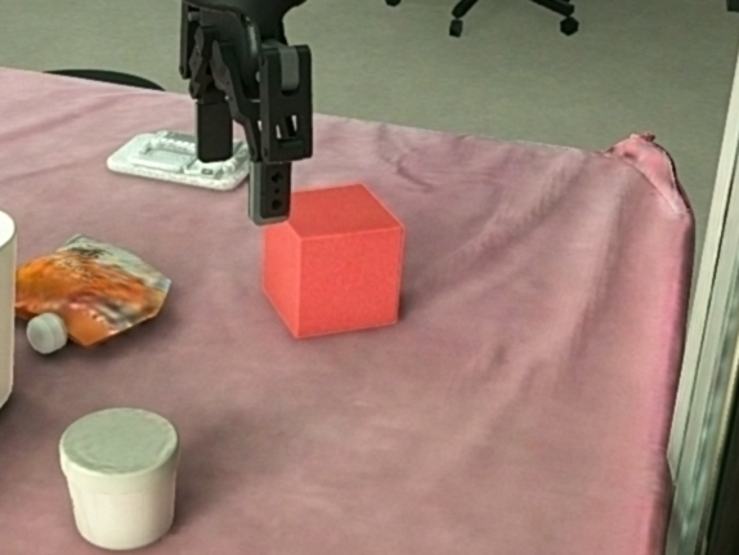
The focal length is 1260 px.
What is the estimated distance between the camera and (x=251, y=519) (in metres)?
0.630

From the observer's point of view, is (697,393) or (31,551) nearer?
(31,551)

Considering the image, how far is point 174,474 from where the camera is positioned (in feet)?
1.983

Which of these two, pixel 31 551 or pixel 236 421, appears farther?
pixel 236 421

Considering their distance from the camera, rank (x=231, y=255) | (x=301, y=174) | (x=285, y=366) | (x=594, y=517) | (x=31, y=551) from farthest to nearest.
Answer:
(x=301, y=174) → (x=231, y=255) → (x=285, y=366) → (x=594, y=517) → (x=31, y=551)

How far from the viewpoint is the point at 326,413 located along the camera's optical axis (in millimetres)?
717

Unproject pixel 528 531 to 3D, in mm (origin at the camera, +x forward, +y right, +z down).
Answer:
(634, 80, 128)

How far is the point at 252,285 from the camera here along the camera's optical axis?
84.8 centimetres

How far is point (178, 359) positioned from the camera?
759 mm

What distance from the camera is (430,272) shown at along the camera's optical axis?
34.38 inches

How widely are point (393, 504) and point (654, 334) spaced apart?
0.255m

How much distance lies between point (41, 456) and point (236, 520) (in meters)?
0.117

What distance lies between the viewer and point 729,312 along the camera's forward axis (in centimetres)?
61.0

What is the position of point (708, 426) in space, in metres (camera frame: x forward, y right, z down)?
(0.642, 0.172, 0.076)

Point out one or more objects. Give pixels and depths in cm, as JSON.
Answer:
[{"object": "orange pouch", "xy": [102, 273], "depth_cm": 78.6}, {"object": "red block", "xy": [358, 245], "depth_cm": 77.1}, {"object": "white round jar", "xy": [113, 526], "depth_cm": 59.2}]

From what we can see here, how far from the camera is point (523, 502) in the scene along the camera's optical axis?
2.147 ft

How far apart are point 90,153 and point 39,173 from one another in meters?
0.055

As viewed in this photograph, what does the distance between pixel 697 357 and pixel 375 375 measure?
0.197 metres
